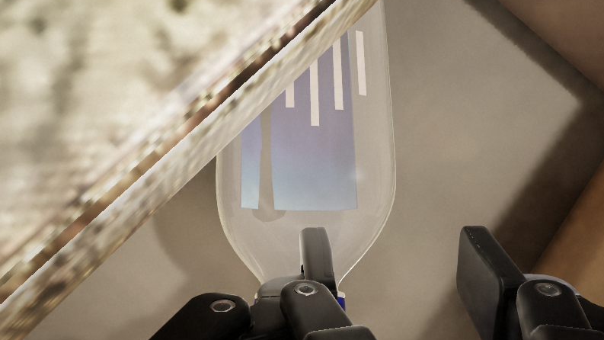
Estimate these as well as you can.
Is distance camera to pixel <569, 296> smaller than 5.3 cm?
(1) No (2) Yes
1
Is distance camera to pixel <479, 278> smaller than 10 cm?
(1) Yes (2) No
2
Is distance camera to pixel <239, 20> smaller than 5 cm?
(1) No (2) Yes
1
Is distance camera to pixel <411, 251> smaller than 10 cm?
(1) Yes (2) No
2
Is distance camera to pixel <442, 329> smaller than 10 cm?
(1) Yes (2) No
2
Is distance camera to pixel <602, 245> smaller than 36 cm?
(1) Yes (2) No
1
